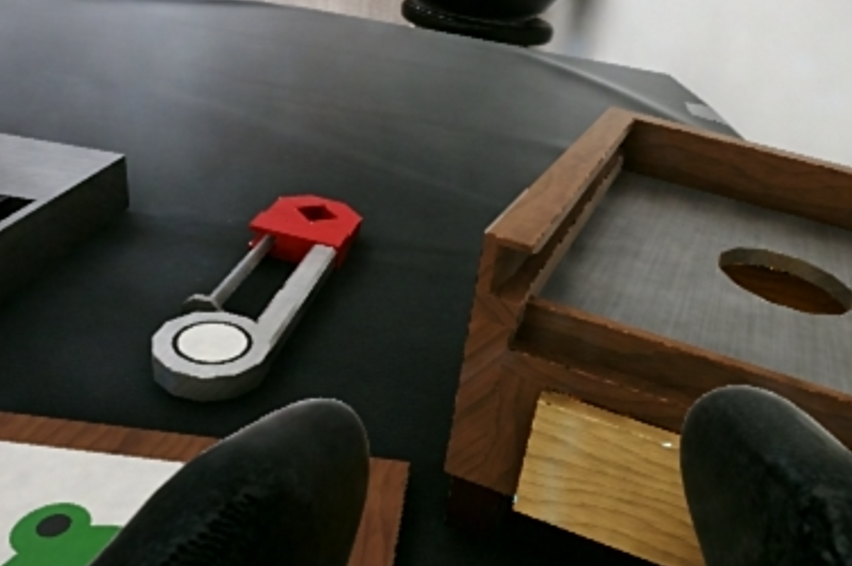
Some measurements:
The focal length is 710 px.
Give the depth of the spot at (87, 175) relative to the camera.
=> 28.2 cm from the camera.
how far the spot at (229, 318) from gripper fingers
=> 17.9 cm.
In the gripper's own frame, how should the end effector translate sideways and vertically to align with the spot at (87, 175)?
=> It's 17.2 cm left and 1.6 cm down.
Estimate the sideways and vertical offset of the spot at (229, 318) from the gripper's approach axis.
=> It's 9.7 cm left and 4.9 cm down.
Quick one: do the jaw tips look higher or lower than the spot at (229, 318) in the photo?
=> The jaw tips are lower in the photo.
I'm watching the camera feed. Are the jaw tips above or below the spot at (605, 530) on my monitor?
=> In the image, the jaw tips are above the spot at (605, 530).
